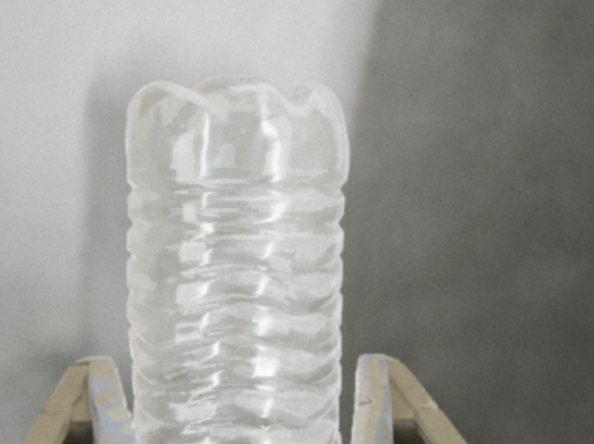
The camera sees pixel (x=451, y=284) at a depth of 26.8 cm.
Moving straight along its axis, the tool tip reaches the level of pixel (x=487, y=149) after 8.3 cm.
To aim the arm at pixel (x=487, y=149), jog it 9.7 cm to the right and 5.5 cm up.
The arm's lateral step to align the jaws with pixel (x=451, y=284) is 8.0 cm to the right.
